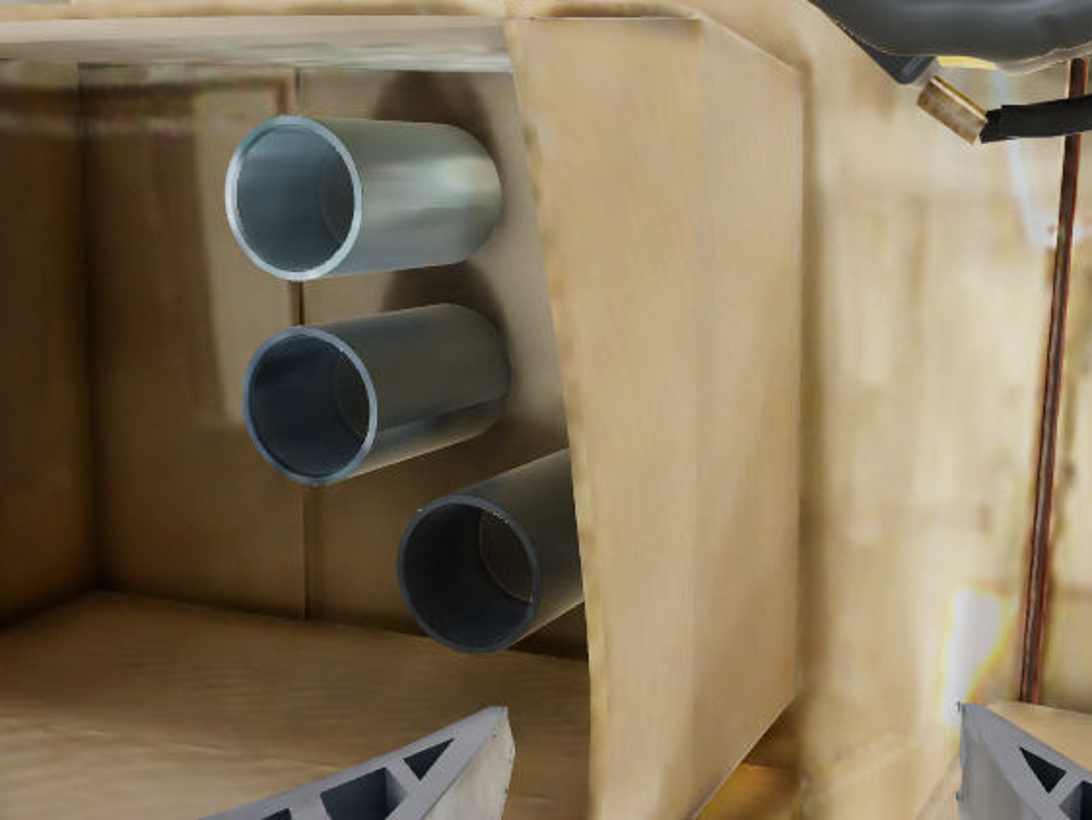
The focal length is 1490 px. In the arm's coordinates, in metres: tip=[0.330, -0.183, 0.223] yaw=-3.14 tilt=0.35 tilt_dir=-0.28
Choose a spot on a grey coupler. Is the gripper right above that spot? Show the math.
Grey coupler: at (374, 372)
Spot straight below the gripper: (1037, 452)
Error right in the image ≈ -0.106 m
Error up in the image ≈ 0.016 m
Image right, in the arm's axes = (cos(yaw), sin(yaw)) = (cos(-3.14), sin(-3.14)) = (-1.000, -0.002)
Image up, in the arm's axes = (-sin(yaw), cos(yaw)) = (0.002, -1.000)
Move = error right * image right + error up * image up = -0.106 * (-1.000, -0.002) + 0.016 * (0.002, -1.000) = (0.106, -0.016) m
New position = tip + move = (0.330, -0.183) + (0.106, -0.016) = (0.436, -0.199) m
Length of the move = sqrt(0.106^2 + (-0.016)^2) = 0.107 m
Lined up (within 0.02 m)? 0.107 >= 0.02, so no
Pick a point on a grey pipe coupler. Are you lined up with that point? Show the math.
Grey pipe coupler: at (469, 558)
Spot straight below the gripper: (1037, 452)
Error right in the image ≈ -0.099 m
Error up in the image ≈ -0.021 m
Image right, in the arm's axes = (cos(yaw), sin(yaw)) = (cos(-3.14), sin(-3.14)) = (-1.000, -0.002)
Image up, in the arm's axes = (-sin(yaw), cos(yaw)) = (0.002, -1.000)
Move = error right * image right + error up * image up = -0.099 * (-1.000, -0.002) + (-0.021) * (0.002, -1.000) = (0.099, 0.021) m
New position = tip + move = (0.330, -0.183) + (0.099, 0.021) = (0.429, -0.162) m
Length of the move = sqrt(0.099^2 + 0.021^2) = 0.101 m
Lined up (within 0.02 m)? 0.101 >= 0.02, so no
